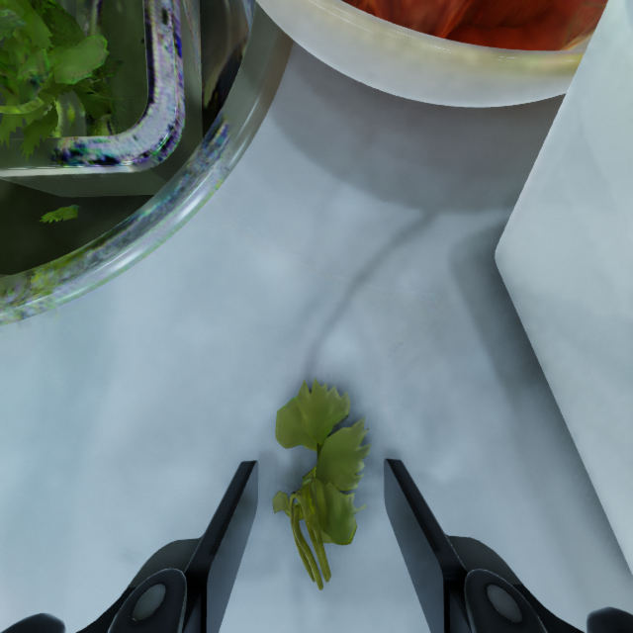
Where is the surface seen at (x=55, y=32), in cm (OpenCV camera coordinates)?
(-12.4, -13.5, 8.8)

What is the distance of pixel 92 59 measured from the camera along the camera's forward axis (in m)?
0.077

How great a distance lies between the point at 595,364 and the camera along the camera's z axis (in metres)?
0.061

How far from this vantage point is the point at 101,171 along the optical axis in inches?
3.29

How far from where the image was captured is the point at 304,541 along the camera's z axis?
0.245 feet

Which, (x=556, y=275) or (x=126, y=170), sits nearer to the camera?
(x=556, y=275)

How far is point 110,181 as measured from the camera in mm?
113

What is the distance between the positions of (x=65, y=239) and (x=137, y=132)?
0.121 metres

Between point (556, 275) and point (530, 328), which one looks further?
point (530, 328)

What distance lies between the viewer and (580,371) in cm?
6.8

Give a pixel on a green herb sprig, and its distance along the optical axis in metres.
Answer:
(335, 507), 0.078 metres

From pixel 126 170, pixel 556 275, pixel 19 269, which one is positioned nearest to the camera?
pixel 556 275

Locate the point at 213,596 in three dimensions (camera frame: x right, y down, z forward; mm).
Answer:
(-25, 69, 45)

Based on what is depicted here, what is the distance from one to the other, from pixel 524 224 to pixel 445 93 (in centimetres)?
5.2

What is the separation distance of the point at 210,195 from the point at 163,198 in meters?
0.025

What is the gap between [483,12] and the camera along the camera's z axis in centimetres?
7.8

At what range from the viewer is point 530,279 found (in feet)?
0.240

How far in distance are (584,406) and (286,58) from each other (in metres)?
0.212
